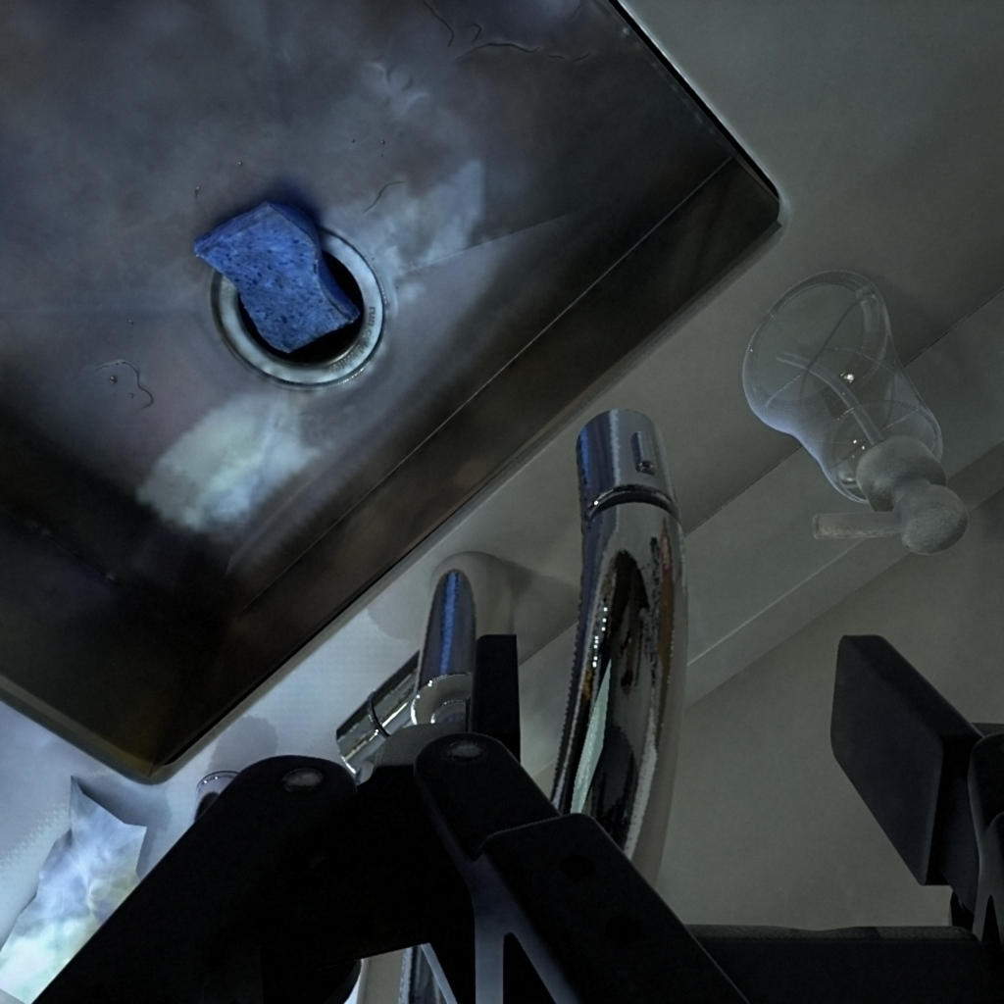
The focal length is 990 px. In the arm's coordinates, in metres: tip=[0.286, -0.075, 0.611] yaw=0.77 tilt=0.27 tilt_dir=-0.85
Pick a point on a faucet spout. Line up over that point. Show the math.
Faucet spout: pixel (615, 653)
Going straight down, the gripper lands at: (552, 132)
Offset right in the image ~ -0.002 m
Offset up in the image ~ -0.035 m
Image right, in the arm's axes = (cos(yaw), sin(yaw)) = (cos(0.77), sin(0.77)) = (0.718, 0.696)
Image up, in the arm's axes = (-sin(yaw), cos(yaw)) = (-0.696, 0.718)
Move = offset right * image right + offset up * image up = -0.002 * (0.718, 0.696) + (-0.035) * (-0.696, 0.718) = (0.023, -0.027) m
Goal = tip + move = (0.286, -0.075) + (0.023, -0.027) = (0.309, -0.102) m
Length of the move = sqrt(0.023**2 + (-0.027)**2) = 0.035 m
Already lined up (within 0.02 m)? 0.035 >= 0.02, so no
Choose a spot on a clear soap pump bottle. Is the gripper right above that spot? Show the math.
Clear soap pump bottle: pixel (803, 366)
Going straight down, the gripper lands at: (552, 132)
Offset right in the image ~ 0.111 m
Offset up in the image ~ -0.064 m
Image right, in the arm's axes = (cos(yaw), sin(yaw)) = (cos(0.77), sin(0.77)) = (0.718, 0.696)
Image up, in the arm's axes = (-sin(yaw), cos(yaw)) = (-0.696, 0.718)
Move = offset right * image right + offset up * image up = 0.111 * (0.718, 0.696) + (-0.064) * (-0.696, 0.718) = (0.124, 0.031) m
Goal = tip + move = (0.286, -0.075) + (0.124, 0.031) = (0.410, -0.044) m
Length of the move = sqrt(0.124**2 + 0.031**2) = 0.128 m
Lined up (within 0.02 m)? 0.128 >= 0.02, so no
